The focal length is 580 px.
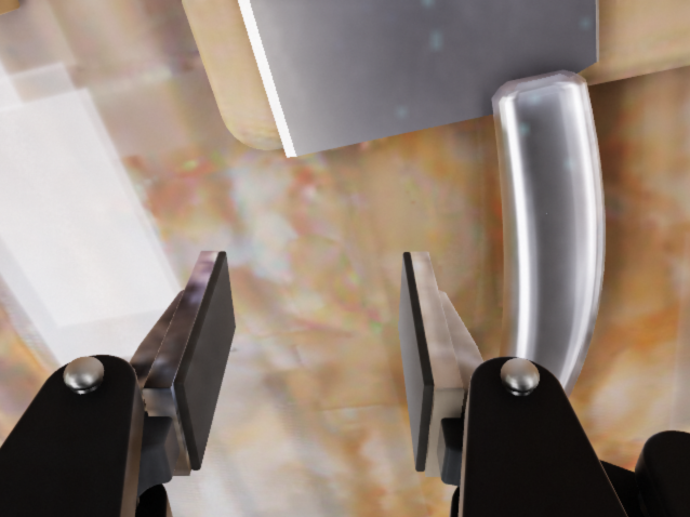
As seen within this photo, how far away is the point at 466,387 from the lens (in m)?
0.086

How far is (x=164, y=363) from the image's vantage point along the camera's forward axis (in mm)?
87

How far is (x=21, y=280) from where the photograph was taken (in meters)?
0.216

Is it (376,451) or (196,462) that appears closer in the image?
(196,462)

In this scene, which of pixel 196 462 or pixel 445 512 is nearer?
pixel 196 462

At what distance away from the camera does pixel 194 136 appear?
0.183m

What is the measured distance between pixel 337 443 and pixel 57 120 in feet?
0.558

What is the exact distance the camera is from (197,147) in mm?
185

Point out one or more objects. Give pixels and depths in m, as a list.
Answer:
- wooden cutting board (255, 129): 0.164 m

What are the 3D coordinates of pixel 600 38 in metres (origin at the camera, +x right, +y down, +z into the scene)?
(0.064, -0.055, 0.146)

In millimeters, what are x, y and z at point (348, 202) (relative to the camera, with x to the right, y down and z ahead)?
(1, -18, 193)

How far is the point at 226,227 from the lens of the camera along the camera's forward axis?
0.200m

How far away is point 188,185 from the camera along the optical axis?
19.2 cm

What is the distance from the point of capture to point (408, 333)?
0.345 feet

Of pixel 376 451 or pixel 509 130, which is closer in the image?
pixel 509 130

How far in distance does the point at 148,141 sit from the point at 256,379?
0.105m

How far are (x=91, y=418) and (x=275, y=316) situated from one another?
0.492 ft

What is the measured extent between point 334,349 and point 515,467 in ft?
0.544
